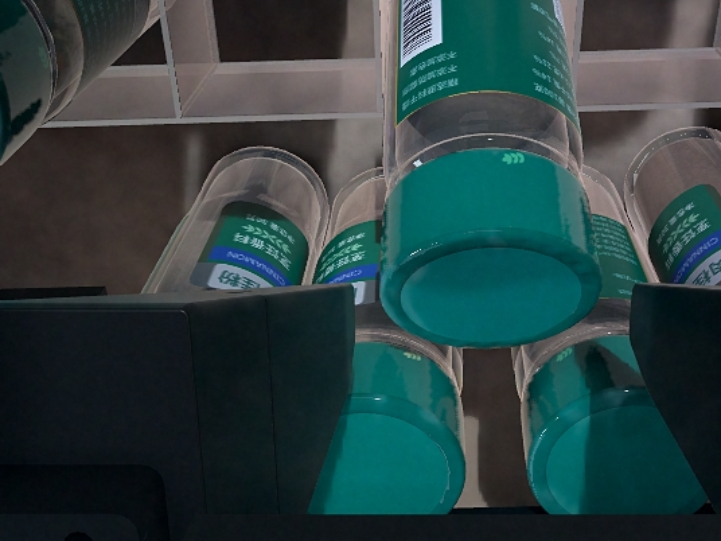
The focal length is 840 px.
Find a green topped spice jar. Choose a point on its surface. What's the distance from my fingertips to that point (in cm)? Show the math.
Where the fingertips would meet: pixel (492, 305), depth: about 14.6 cm
Green topped spice jar: pixel (488, 98), depth: about 15.9 cm
Ahead = object depth - fingertip depth = 15.9 - 14.6 = 1.3 cm
Right of the fingertips: about 0.0 cm
Down from the fingertips: about -3.8 cm
Total distance = sqrt(ahead^2 + right^2 + down^2) = sqrt(1.3^2 + 0.0^2 + (-3.8)^2) = 4.0 cm
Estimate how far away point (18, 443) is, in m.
0.075
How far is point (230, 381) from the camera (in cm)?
8.2
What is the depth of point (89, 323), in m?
0.071
